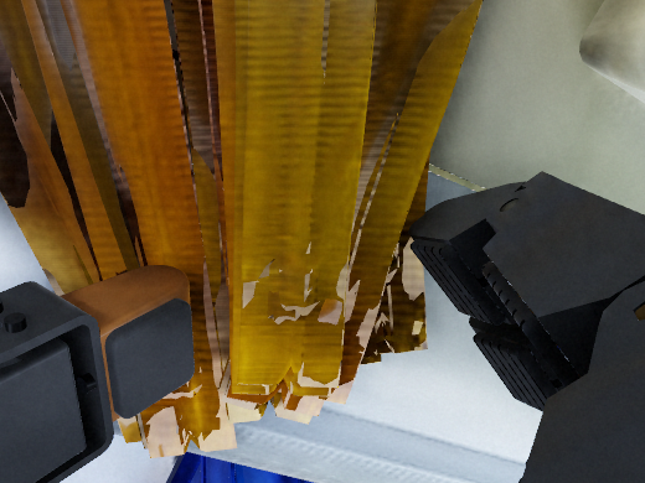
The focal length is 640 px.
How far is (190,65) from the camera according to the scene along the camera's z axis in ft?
0.441

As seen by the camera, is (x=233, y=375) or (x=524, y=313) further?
(x=233, y=375)

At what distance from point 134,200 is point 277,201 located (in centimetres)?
3.3

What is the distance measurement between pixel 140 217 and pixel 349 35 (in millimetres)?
60

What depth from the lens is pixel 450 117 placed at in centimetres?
15.3

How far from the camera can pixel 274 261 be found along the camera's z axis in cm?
13.9

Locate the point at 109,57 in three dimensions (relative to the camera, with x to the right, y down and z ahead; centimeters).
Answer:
(-4.3, -3.7, 12.7)

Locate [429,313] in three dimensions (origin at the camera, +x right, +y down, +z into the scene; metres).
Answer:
(0.029, 0.020, 0.177)

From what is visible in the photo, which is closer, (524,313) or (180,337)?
(524,313)

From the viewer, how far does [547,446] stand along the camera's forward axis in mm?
63

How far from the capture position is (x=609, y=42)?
0.472 ft

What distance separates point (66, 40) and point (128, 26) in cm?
1.3

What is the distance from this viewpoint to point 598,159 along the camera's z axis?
166mm

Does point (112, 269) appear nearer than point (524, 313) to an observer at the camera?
No

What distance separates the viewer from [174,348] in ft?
0.453

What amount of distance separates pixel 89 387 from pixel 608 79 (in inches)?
5.36

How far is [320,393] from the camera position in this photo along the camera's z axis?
0.157 metres
